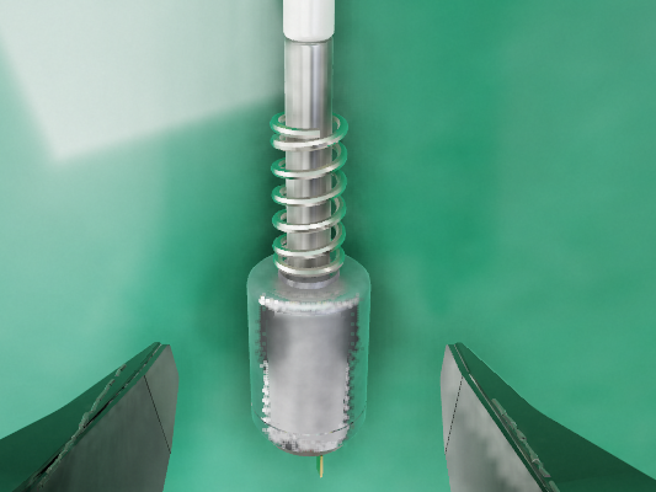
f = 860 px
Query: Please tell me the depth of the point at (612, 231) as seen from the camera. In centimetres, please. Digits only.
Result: 15.2
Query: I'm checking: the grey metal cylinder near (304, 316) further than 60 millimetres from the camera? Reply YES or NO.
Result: YES
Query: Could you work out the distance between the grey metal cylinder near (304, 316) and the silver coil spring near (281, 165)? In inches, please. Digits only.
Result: 1.0
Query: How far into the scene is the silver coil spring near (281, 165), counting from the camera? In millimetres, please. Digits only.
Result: 137
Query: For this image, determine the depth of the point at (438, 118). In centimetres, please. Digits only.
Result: 14.3
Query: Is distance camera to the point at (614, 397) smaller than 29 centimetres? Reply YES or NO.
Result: YES
